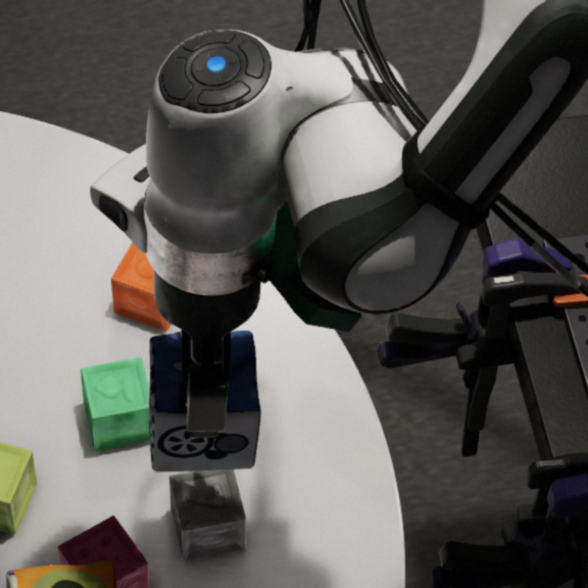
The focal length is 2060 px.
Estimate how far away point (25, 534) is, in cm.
173.4
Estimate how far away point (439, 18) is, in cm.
312.0
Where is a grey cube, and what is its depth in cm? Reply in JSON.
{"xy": [213, 531], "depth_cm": 170.2}
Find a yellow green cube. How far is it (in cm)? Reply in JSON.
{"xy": [2, 476], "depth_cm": 170.8}
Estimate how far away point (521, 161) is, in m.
1.242
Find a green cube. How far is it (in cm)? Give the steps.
Location: (119, 424)
Edges: (109, 362), (126, 445)
Apparent size = √((126 − 109)² + (445 − 362)²) = 85 px
Actual size ≈ 7.4 cm
Depth = focal length × actual size ÷ apparent size = 2060 × 7.4 ÷ 85 = 179.3 cm
